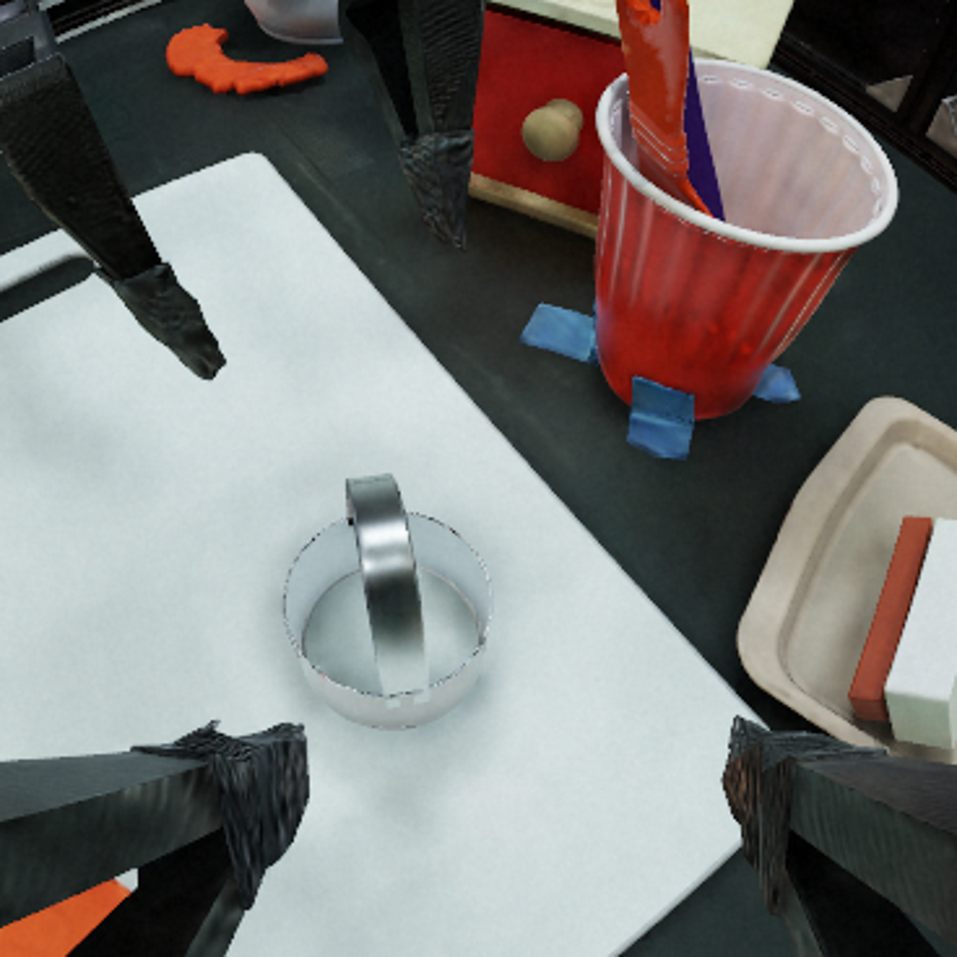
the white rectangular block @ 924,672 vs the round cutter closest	The round cutter
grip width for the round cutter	61 mm
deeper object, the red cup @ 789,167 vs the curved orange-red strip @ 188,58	The curved orange-red strip
